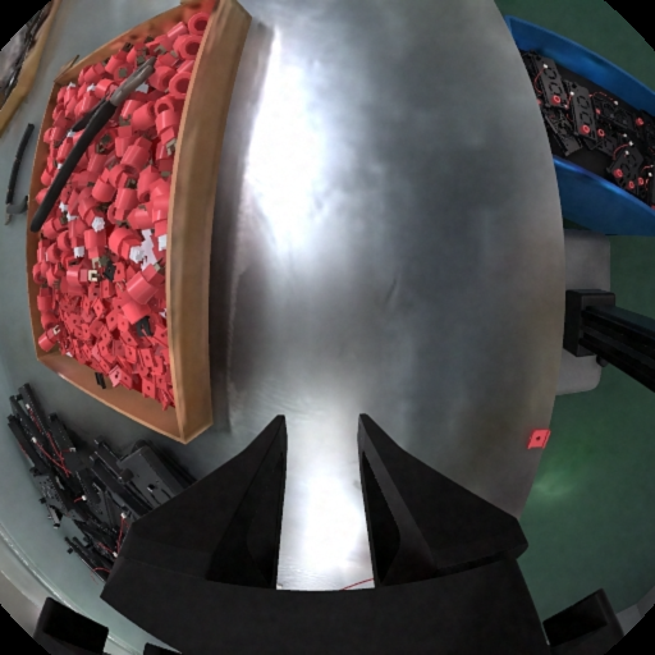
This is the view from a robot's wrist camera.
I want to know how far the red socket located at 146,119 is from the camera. 128 millimeters
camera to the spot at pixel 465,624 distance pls 23 millimeters
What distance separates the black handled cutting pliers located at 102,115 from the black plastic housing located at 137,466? 276 millimeters
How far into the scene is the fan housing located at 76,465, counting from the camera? 225 millimeters
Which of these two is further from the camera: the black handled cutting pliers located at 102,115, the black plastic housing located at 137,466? the black plastic housing
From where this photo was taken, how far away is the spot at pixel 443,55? 110 millimeters
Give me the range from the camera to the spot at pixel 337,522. 203 millimeters
